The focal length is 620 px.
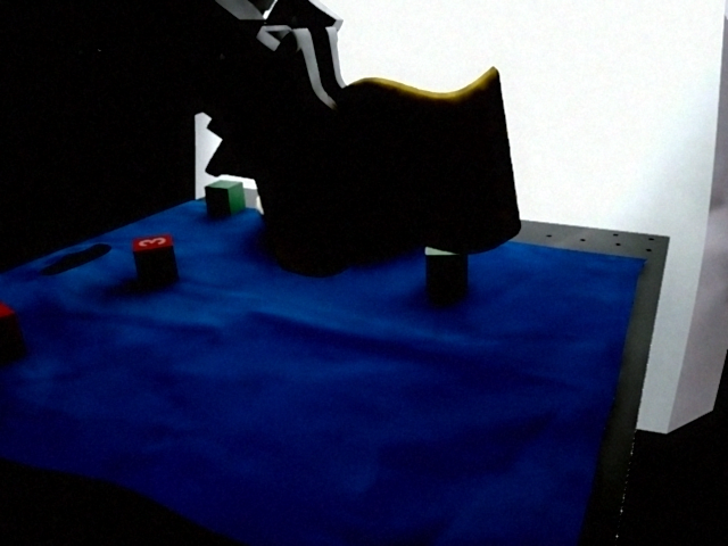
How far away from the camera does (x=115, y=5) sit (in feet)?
0.73

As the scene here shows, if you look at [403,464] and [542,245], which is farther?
[542,245]

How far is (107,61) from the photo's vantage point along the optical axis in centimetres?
16.8

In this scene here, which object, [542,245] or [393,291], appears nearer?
[393,291]

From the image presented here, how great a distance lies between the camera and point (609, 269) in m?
0.49

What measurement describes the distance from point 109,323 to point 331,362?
0.17 metres

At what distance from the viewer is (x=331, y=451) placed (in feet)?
0.99

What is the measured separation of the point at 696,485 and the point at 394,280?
1129 mm

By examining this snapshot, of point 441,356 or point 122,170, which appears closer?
point 122,170

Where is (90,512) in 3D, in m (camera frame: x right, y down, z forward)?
(-0.119, 0.104, 0.272)

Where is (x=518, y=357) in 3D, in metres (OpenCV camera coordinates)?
(0.092, 0.051, 0.374)

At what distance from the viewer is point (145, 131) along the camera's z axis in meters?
0.17

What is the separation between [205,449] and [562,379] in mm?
197

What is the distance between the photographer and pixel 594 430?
1.013 feet

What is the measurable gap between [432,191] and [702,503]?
1286 mm

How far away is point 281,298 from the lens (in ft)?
1.52

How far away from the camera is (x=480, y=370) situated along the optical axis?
362 mm
